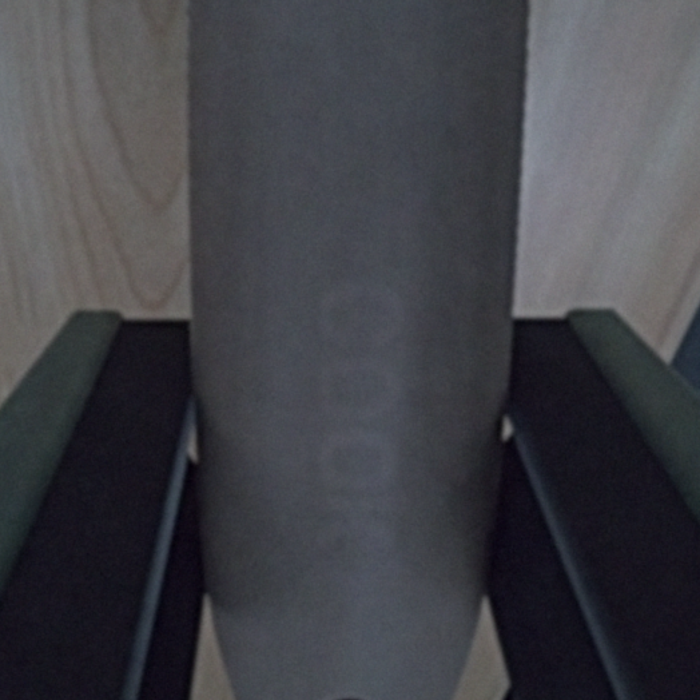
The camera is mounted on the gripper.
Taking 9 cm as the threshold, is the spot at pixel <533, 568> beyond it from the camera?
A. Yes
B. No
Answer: B
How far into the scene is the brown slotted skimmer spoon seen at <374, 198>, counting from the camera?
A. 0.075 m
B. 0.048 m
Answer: B
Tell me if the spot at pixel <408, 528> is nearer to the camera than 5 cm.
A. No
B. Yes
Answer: A
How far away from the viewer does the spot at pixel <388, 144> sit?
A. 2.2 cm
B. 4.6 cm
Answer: B
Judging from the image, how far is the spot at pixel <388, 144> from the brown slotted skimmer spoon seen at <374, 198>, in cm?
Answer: 0.3 cm
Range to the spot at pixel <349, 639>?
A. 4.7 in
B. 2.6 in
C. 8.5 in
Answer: B
